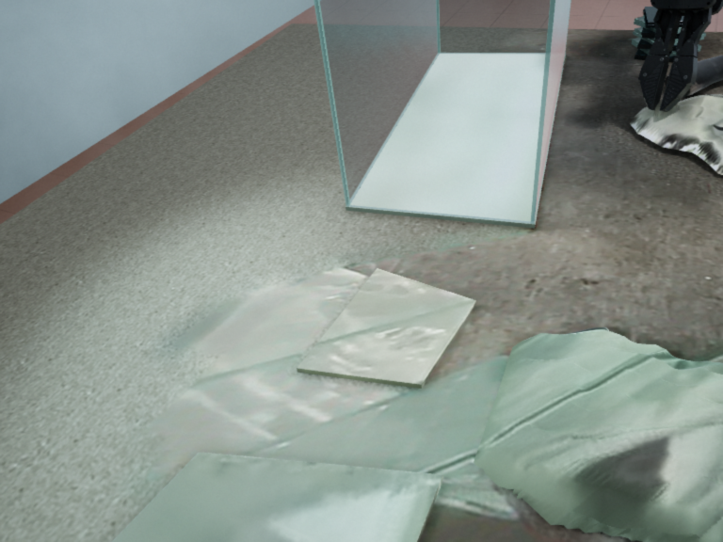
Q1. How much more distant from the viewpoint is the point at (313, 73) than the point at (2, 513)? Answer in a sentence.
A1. The point at (313, 73) is farther by 0.704 meters.

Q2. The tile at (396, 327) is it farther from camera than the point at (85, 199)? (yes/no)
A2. no

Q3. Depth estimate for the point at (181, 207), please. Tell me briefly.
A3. 0.858 meters.

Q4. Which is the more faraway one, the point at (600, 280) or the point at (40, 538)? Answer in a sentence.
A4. It's the point at (600, 280).

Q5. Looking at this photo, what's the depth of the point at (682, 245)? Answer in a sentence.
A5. It's roughly 0.668 meters from the lens.

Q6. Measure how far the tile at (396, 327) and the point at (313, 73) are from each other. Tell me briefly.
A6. Just about 0.774 meters.

